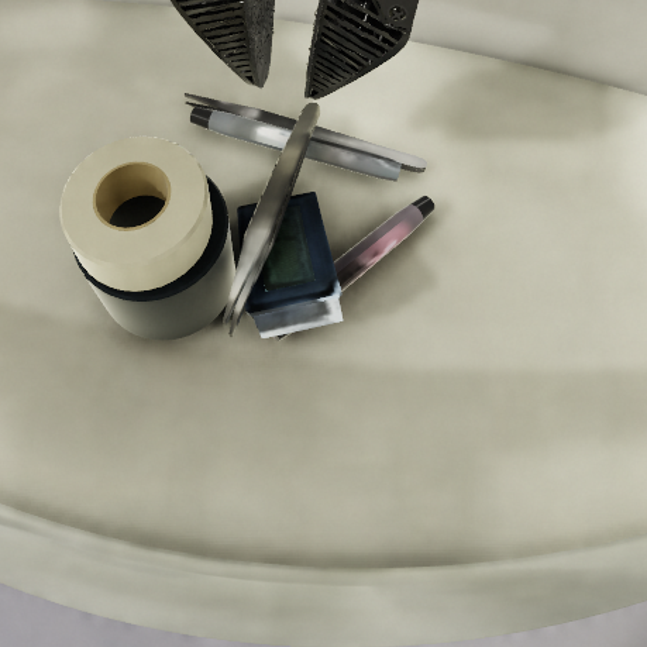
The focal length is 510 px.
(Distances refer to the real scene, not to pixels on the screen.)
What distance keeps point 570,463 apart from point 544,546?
0.111ft

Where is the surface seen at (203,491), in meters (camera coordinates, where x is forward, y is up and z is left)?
(0.163, -0.057, 0.041)

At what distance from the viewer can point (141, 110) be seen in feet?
0.719

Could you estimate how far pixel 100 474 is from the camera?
0.528ft

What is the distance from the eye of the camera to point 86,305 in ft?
0.598

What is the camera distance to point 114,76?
226 mm

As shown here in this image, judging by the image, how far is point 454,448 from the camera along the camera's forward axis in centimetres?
17.4

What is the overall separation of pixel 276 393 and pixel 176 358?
3.7cm

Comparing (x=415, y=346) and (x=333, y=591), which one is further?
(x=415, y=346)

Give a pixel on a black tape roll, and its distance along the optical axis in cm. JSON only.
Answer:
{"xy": [174, 316], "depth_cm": 16.3}

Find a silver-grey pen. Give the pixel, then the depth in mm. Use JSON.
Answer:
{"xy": [317, 150], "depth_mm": 208}

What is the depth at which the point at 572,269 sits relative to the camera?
8.11 inches

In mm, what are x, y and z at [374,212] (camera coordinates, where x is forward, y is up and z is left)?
(209, 47, -21)

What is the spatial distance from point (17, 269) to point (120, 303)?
2.77 inches

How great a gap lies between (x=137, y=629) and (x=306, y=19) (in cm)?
28.9

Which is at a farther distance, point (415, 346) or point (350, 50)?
point (415, 346)

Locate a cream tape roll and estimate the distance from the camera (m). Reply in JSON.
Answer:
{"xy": [182, 238], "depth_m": 0.138}

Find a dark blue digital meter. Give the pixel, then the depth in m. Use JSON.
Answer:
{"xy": [299, 274], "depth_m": 0.163}

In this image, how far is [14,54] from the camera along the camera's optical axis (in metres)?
0.226

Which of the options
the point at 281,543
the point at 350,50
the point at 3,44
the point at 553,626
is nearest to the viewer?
the point at 553,626

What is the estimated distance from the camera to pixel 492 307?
196 mm
